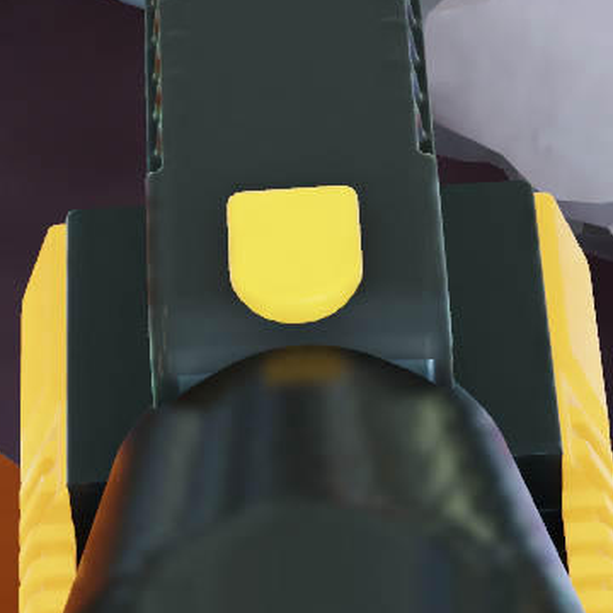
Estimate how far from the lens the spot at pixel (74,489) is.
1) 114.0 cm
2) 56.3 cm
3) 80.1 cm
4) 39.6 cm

2)

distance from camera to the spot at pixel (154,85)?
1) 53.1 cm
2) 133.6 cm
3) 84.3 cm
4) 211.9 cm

1)

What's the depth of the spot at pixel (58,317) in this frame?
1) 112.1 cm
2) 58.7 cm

2)

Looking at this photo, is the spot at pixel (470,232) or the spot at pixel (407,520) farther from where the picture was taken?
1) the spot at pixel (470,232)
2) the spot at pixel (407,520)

1)

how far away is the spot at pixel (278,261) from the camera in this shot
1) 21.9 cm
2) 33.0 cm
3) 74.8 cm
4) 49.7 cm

4)

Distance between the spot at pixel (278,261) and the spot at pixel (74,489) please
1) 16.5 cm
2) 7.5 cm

2)

